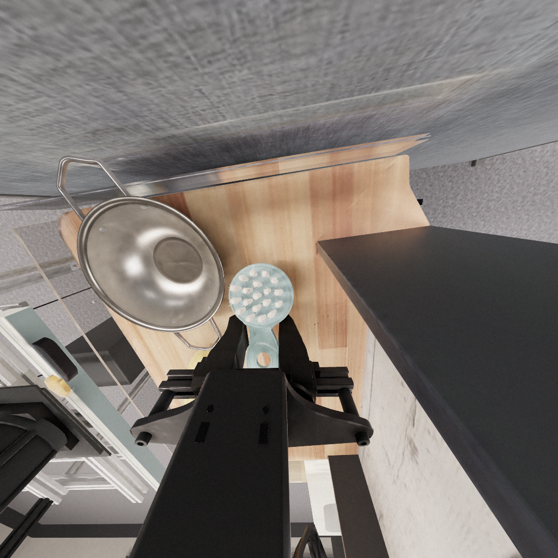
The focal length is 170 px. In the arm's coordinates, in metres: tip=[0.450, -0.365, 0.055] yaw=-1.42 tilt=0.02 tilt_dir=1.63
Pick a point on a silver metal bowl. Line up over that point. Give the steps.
Silver metal bowl: at (161, 253)
Where the gripper would land: (267, 308)
Gap right in the image ≈ -0.086 m
Gap up in the image ≈ 0.054 m
Image right, in the arm's axes = (cos(yaw), sin(yaw)) = (cos(-1.42), sin(-1.42)) = (0.150, -0.989)
Image up, in the arm's axes = (-sin(yaw), cos(yaw)) = (0.989, 0.150)
Move = gap right · image right + gap up · image up = -0.086 · (0.150, -0.989) + 0.054 · (0.989, 0.150) = (0.041, 0.093) m
Target = tip + move = (0.450, -0.365) + (0.041, 0.093) = (0.491, -0.272) m
Length of the move = √(0.041² + 0.093²) = 0.102 m
Lined up before moving (within 0.02 m)? 0.102 ≥ 0.02, so no
